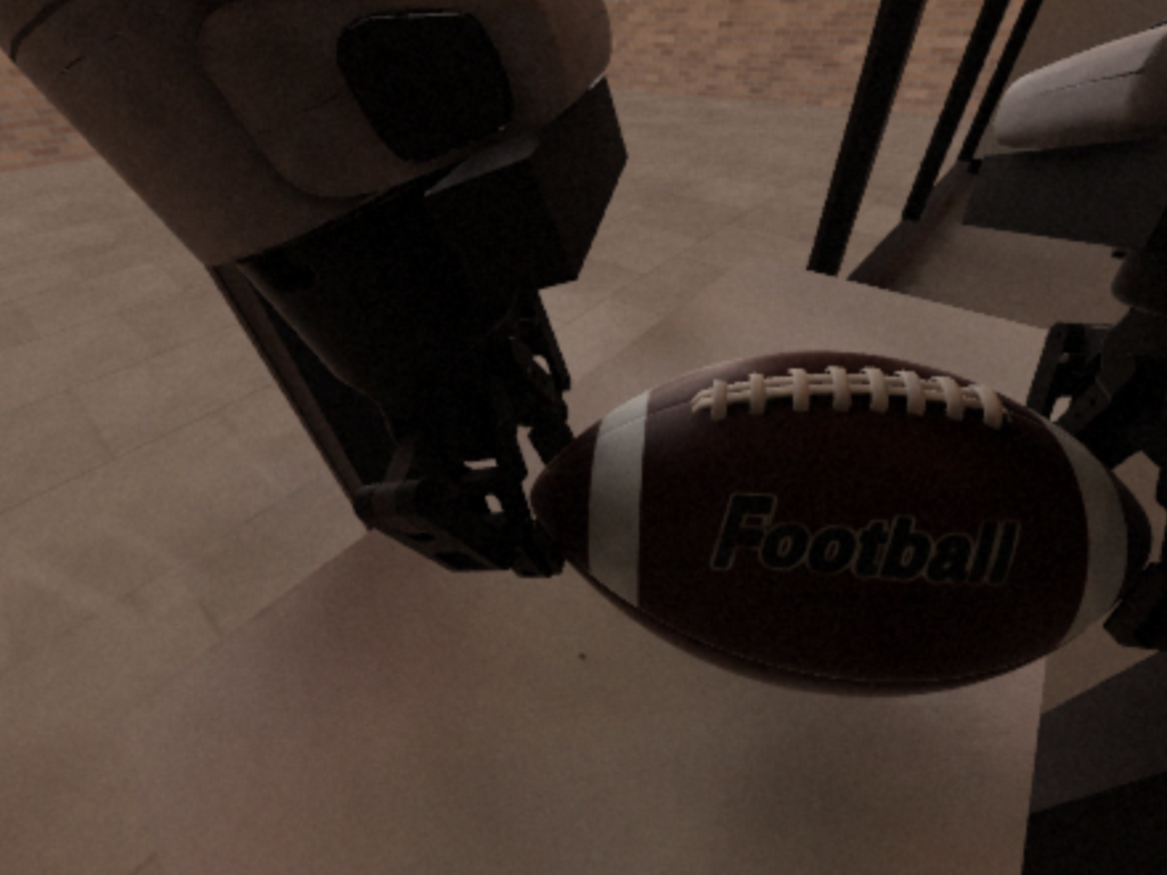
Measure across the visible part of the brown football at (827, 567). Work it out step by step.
Physical size ≈ 12.9 cm
Endpoints: (797, 691), (881, 355)
Apparent size = √((881 - 797)² + (691 - 355)²) = 346 px
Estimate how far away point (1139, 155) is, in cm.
12.0
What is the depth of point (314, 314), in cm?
13.1
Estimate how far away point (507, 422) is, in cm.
18.2
